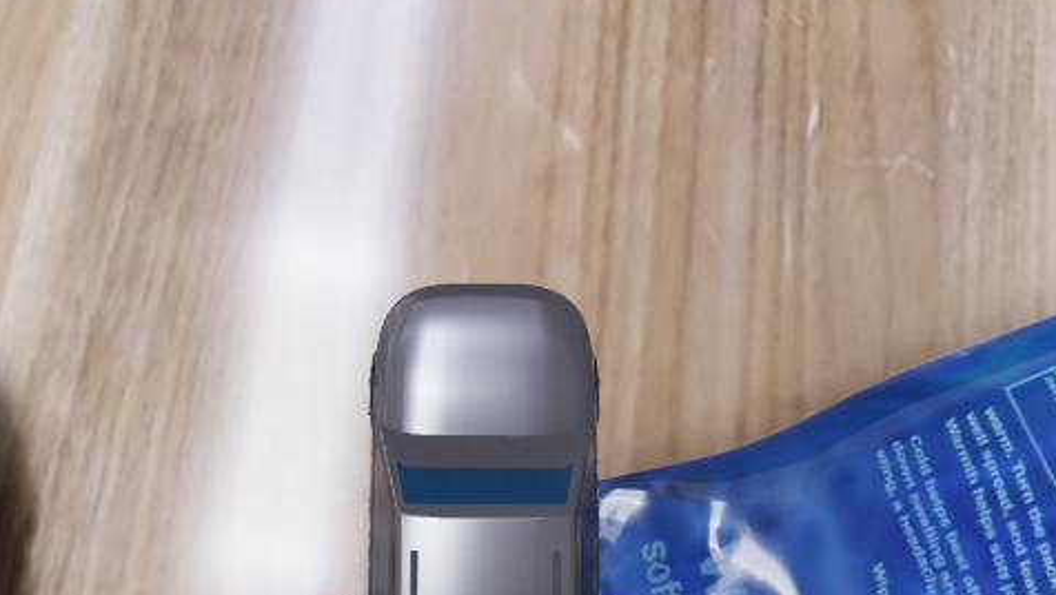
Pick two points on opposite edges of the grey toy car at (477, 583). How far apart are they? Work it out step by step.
Actual span ≈ 2.8 cm
Opposite edges: (368, 583), (600, 583)
Span in pixels = 600 - 368 = 232 px
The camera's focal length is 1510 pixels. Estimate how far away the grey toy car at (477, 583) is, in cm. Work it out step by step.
Distance = focal length × actual span / span in pixels = 1510 × 2.8 / 232 = 18.2 cm
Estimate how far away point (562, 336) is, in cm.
19.2
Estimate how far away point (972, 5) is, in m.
0.343
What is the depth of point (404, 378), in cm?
19.0
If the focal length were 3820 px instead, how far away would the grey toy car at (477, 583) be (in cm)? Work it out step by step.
Distance = focal length × actual span / span in pixels = 3820 × 2.8 / 232 = 46.1 cm
